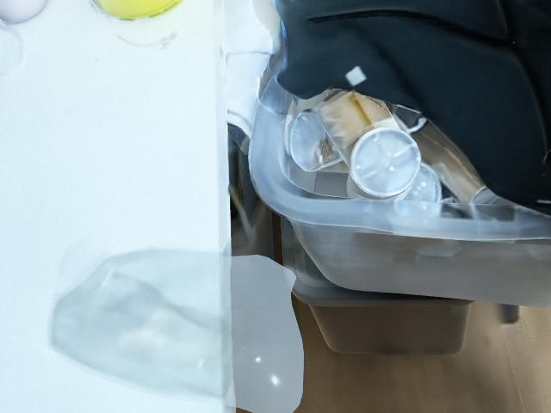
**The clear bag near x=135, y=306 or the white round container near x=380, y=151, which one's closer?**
clear bag

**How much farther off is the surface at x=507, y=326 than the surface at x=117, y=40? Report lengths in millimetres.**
486

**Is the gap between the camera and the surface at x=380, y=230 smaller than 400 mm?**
No

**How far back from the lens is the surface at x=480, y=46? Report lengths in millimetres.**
615

